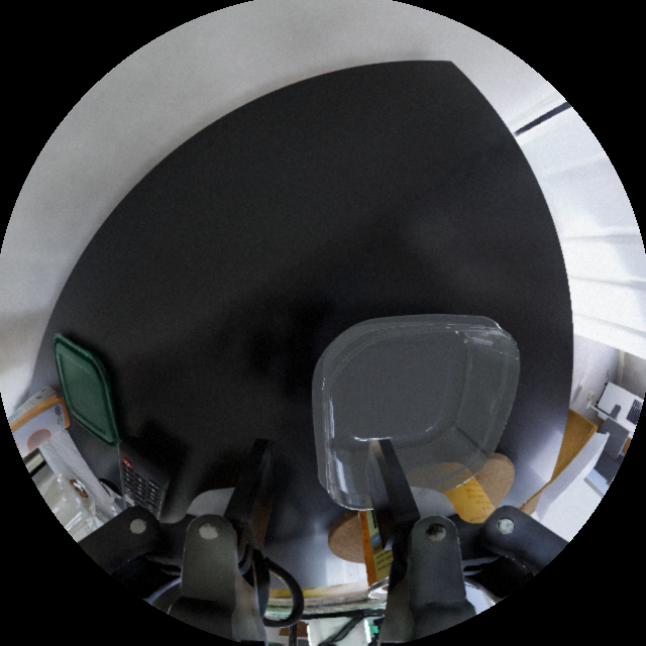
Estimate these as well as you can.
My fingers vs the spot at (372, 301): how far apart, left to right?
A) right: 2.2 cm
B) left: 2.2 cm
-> A) right: 2.2 cm
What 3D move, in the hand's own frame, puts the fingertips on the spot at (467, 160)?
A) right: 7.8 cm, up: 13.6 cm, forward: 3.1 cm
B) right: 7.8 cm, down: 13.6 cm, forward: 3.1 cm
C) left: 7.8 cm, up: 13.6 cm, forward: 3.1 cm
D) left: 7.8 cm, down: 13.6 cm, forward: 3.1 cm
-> A) right: 7.8 cm, up: 13.6 cm, forward: 3.1 cm
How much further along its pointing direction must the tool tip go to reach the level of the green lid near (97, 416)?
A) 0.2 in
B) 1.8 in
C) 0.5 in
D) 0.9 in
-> D) 0.9 in
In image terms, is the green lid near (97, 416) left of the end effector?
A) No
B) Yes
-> B) Yes
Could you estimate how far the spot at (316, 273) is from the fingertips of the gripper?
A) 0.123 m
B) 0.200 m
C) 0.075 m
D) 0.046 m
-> C) 0.075 m
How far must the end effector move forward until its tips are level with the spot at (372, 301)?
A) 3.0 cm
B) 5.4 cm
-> A) 3.0 cm
